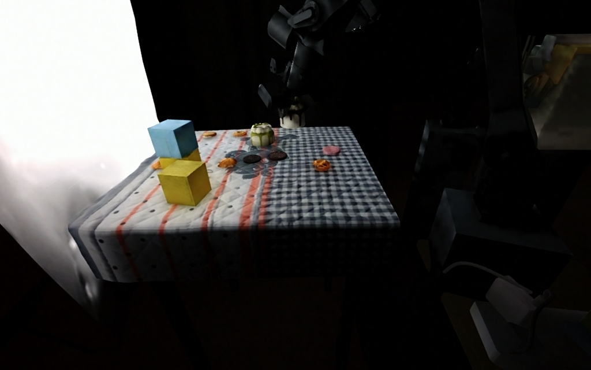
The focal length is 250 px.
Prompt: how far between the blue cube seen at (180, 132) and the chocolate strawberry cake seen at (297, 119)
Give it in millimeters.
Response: 280

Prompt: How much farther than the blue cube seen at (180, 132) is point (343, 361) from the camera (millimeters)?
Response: 240

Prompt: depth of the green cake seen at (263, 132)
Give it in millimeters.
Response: 671

